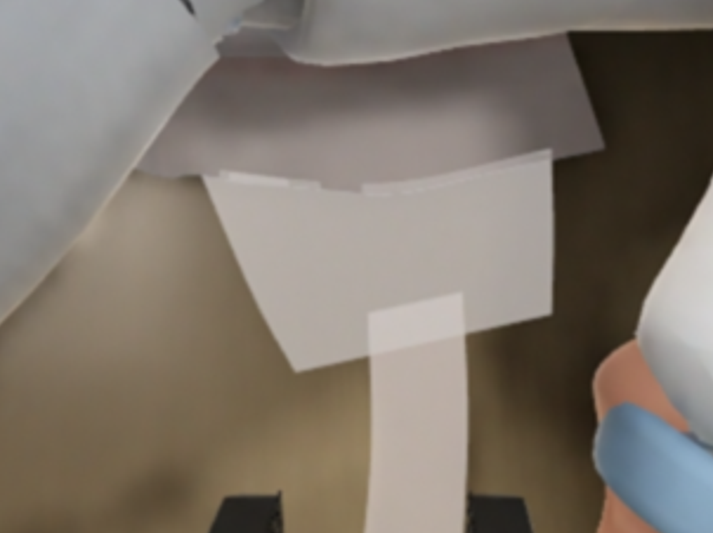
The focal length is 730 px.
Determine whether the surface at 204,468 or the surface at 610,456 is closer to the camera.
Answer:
surface at 610,456
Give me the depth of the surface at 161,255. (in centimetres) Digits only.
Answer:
17.6
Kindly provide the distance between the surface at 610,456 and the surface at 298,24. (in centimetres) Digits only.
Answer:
9.4
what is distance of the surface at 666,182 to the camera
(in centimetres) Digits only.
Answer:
17.2
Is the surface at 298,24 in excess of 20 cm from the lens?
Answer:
No
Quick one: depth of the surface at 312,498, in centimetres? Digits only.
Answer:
15.6
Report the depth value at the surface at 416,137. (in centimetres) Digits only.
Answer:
17.7
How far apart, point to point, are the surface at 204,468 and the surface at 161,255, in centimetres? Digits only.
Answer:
5.0
